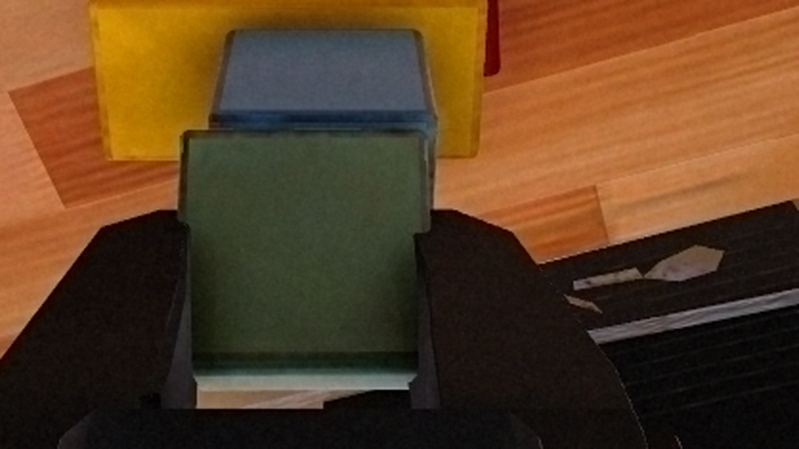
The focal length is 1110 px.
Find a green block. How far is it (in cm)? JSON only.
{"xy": [274, 214], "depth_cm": 13.0}
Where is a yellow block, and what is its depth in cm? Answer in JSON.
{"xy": [178, 33], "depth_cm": 17.0}
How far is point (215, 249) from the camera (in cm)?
12.9
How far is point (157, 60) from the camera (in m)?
0.172
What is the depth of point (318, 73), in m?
0.154
